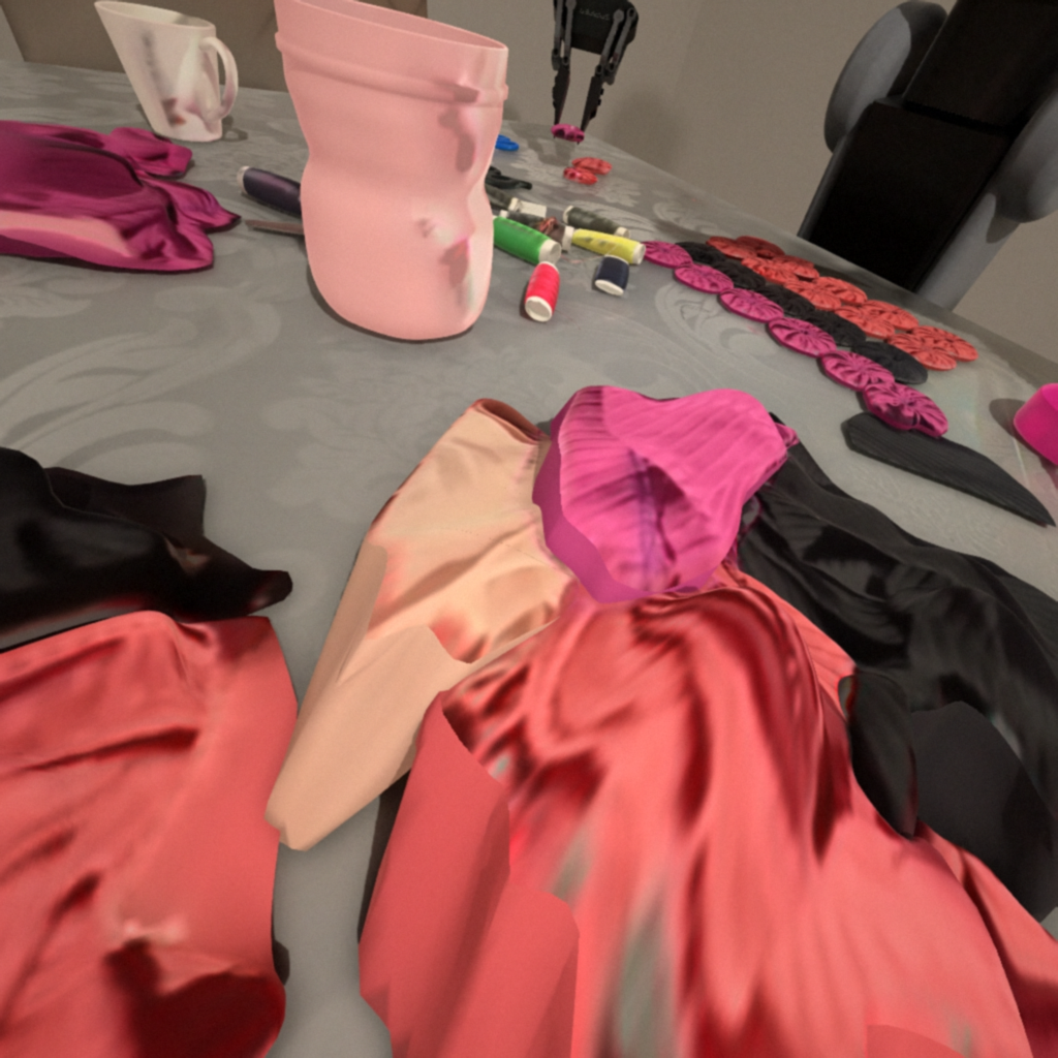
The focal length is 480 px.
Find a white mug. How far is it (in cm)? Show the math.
Pixel: (169, 79)
Opposite edges: (131, 82), (220, 40)
Span in the image = √((220 - 131)² + (82 - 40)²) = 98 px
Actual span ≈ 7.7 cm
Distance from the camera = focal length × actual span / span in the image = 480 × 7.7 / 98 = 37.7 cm
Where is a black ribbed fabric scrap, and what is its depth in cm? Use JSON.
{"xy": [888, 446], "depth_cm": 25.9}
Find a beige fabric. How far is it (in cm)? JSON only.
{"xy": [470, 540], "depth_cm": 11.6}
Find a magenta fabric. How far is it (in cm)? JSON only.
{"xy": [609, 461], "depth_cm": 14.0}
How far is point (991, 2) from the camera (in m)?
0.460
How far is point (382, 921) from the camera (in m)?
0.089
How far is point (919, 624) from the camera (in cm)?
14.0
